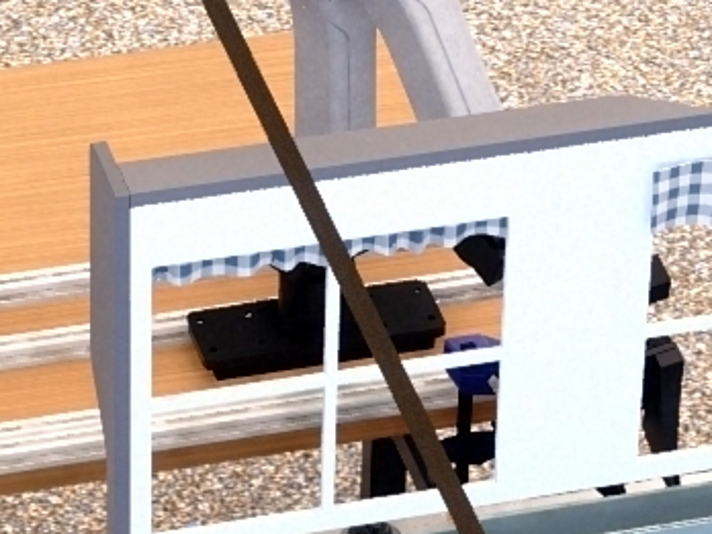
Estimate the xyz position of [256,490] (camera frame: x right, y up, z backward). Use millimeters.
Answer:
(-93, -209, -4852)

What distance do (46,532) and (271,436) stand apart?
77.7cm

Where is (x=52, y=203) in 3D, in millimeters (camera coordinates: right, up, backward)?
(-251, 53, -4299)

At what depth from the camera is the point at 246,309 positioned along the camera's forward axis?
4144 millimetres

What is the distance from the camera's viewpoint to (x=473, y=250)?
387.2 centimetres

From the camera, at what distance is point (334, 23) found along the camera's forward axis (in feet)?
12.865

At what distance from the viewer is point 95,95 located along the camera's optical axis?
4434mm

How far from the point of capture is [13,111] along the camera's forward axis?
173.62 inches

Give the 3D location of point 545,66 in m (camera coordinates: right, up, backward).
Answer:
(0.200, 0.212, -5.459)

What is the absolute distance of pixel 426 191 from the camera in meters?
3.454

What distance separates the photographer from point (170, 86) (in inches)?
175.08

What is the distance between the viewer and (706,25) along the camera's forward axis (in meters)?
5.533

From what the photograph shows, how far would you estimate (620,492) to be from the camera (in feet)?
12.496
